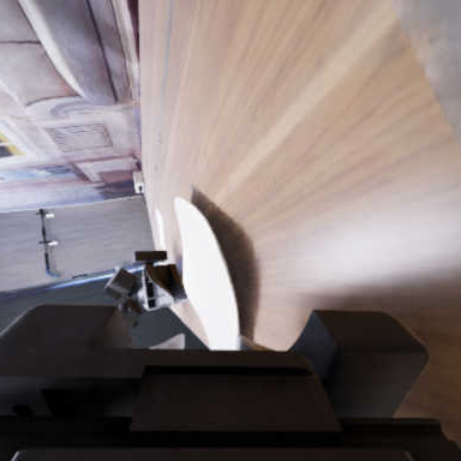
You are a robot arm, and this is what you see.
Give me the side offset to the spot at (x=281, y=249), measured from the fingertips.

Right 5.0 centimetres.

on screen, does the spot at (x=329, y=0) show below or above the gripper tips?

Above.

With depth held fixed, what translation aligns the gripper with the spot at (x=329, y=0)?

Right 5.2 centimetres, up 18.2 centimetres.

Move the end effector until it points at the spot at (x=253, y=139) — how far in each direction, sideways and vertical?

Right 3.3 centimetres, up 12.8 centimetres.

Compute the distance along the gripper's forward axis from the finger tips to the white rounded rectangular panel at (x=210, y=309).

14.7 centimetres.

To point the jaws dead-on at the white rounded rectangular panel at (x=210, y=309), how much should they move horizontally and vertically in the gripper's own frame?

Left 0.4 centimetres, down 11.4 centimetres.

